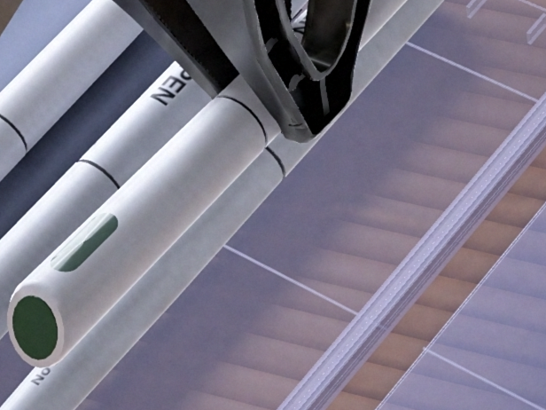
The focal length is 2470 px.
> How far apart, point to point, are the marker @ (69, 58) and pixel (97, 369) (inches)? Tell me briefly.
Somewhere around 2.9 inches.
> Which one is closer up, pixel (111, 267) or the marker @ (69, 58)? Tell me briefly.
Going with pixel (111, 267).
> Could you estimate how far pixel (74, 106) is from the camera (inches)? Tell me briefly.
Roughly 19.3 inches.
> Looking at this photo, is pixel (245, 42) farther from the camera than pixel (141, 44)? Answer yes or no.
No.
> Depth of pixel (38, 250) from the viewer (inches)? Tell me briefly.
About 17.8 inches.
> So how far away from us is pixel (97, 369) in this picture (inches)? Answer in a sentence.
It's 17.2 inches away.
